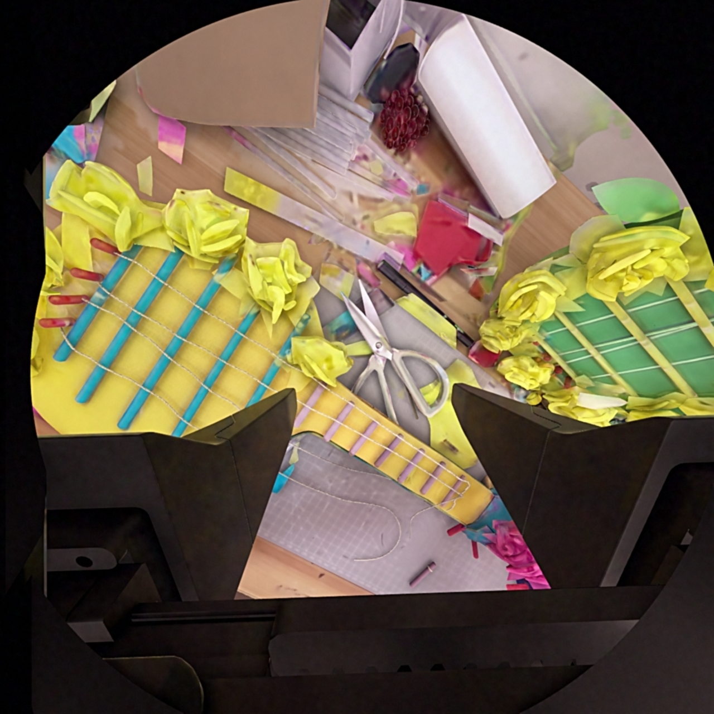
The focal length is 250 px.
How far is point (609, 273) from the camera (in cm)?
16.4
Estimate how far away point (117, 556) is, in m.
0.040
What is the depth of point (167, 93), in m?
0.211
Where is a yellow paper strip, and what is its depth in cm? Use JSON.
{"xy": [433, 318], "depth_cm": 27.5}
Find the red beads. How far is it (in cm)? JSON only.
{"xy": [401, 115], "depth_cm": 25.2}
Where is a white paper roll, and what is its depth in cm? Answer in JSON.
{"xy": [458, 86], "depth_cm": 22.5}
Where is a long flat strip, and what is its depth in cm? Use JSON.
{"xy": [247, 192], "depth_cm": 24.3}
